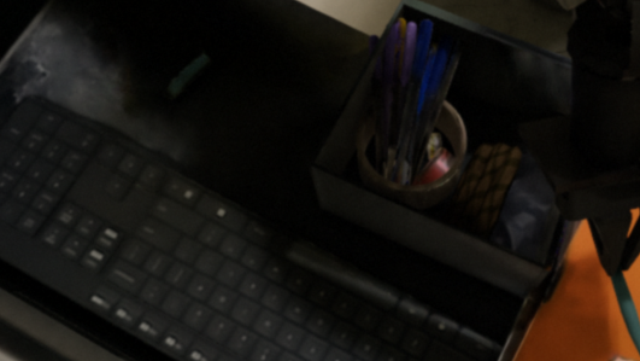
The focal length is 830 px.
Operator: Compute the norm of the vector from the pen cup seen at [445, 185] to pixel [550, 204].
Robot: Roughly 8cm
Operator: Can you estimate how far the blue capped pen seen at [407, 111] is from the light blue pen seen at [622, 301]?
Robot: Roughly 22cm
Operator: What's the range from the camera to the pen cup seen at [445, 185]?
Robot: Roughly 65cm
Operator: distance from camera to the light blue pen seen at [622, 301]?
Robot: Roughly 52cm
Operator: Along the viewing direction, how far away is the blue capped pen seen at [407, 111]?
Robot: Roughly 65cm
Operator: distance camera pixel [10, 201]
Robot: Roughly 69cm
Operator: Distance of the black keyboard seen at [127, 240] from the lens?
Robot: Roughly 68cm
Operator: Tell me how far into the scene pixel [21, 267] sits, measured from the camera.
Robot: Roughly 67cm
